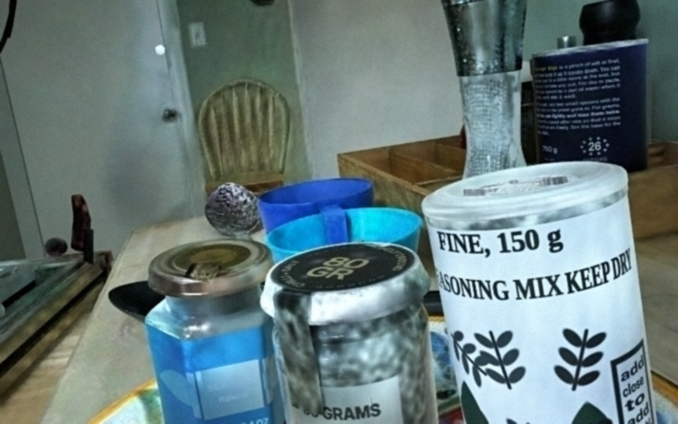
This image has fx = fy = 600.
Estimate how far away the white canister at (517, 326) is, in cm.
14.1
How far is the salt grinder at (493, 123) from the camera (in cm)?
45.0
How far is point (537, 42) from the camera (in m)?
0.771
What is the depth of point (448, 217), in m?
0.141
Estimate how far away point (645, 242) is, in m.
0.455
